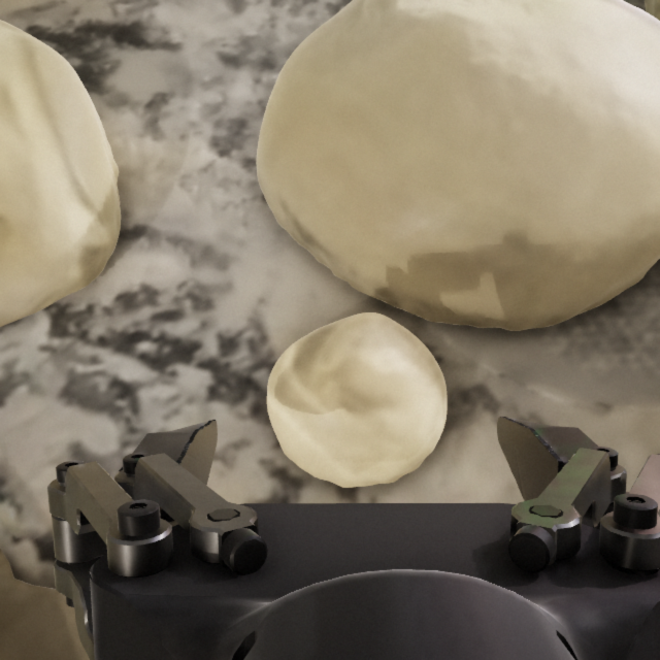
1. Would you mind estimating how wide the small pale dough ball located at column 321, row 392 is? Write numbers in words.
Six centimetres.
